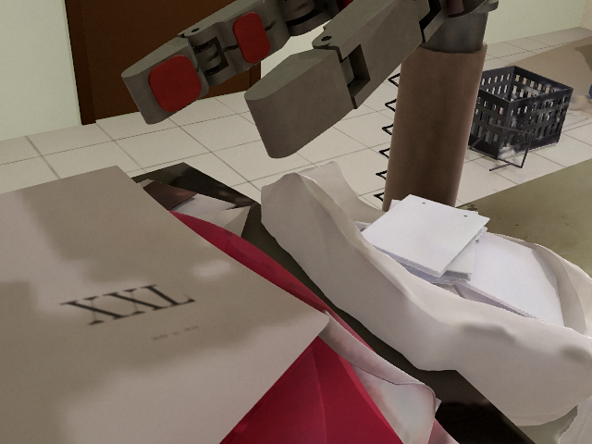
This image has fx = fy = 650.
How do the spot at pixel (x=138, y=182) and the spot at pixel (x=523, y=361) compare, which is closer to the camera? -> spot at pixel (x=523, y=361)
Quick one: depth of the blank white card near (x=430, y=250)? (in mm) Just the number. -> 600
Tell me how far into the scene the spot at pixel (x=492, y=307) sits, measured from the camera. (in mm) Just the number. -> 496
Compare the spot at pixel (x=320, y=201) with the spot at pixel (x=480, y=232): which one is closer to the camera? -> spot at pixel (x=320, y=201)
